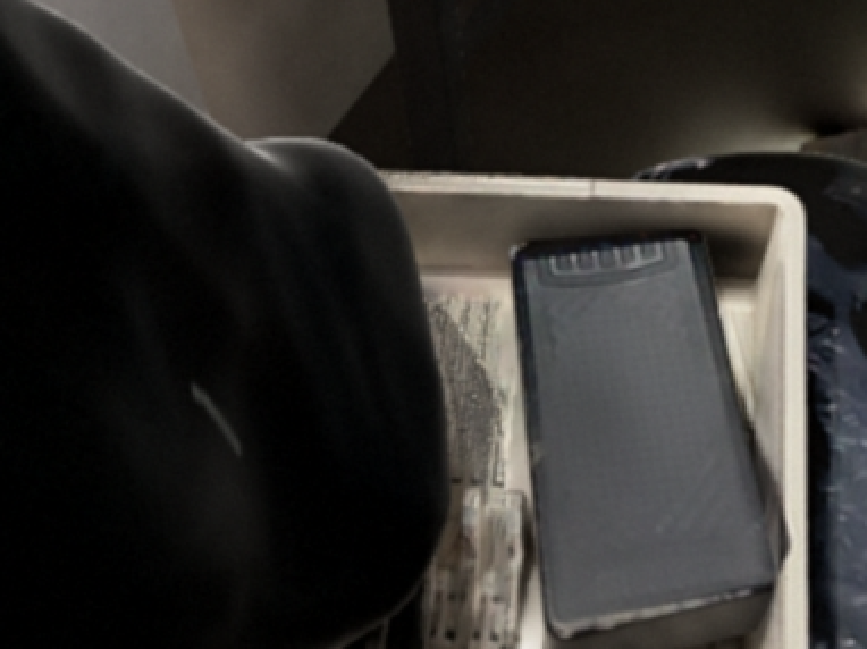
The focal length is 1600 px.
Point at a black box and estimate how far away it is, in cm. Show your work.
Position in the image: (691, 518)
Opposite edges: (526, 459), (746, 438)
Span in the image = √((746 − 526)² + (459 − 438)²) = 221 px
Actual span ≈ 12.6 cm
Distance from the camera = focal length × actual span / span in the image = 1600 × 12.6 / 221 = 91.2 cm
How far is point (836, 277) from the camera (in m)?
1.065
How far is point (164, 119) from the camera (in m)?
0.723
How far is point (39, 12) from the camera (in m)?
0.661
